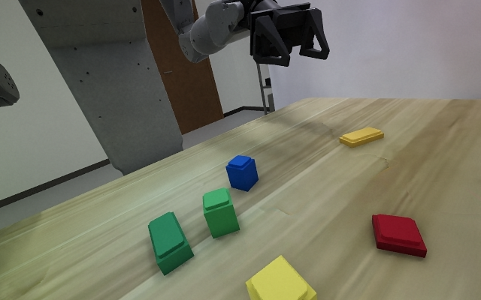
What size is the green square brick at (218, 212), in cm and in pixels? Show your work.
True size ~ 5.1 cm
Opposite edges: (212, 190), (225, 234)
Size in the image = sqrt((225 - 212)**2 + (234 - 190)**2) = 46 px
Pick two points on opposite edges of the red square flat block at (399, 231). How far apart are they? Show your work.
True size ~ 3.2 cm
Opposite edges: (396, 251), (402, 216)
Size in the image = sqrt((402 - 396)**2 + (251 - 216)**2) = 36 px
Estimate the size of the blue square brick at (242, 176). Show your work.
True size ~ 5.4 cm
Opposite edges: (238, 155), (245, 191)
Size in the image = sqrt((245 - 238)**2 + (191 - 155)**2) = 37 px
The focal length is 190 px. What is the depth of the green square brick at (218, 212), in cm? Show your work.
Distance from the camera = focal length * true size / size in the image = 190 * 5.1 / 46 = 21.1 cm
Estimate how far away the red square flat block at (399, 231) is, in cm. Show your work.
Distance from the camera = focal length * true size / size in the image = 190 * 3.2 / 36 = 16.9 cm
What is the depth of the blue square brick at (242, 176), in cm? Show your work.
Distance from the camera = focal length * true size / size in the image = 190 * 5.4 / 37 = 27.7 cm
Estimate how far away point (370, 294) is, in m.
0.138
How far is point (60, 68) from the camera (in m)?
0.364
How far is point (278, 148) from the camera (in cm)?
38.1
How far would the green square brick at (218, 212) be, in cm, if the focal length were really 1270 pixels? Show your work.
Distance from the camera = focal length * true size / size in the image = 1270 * 5.1 / 46 = 140.8 cm
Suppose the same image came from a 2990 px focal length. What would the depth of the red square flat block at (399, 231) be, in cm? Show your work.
Distance from the camera = focal length * true size / size in the image = 2990 * 3.2 / 36 = 265.8 cm
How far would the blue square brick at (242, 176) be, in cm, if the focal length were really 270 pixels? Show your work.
Distance from the camera = focal length * true size / size in the image = 270 * 5.4 / 37 = 39.4 cm
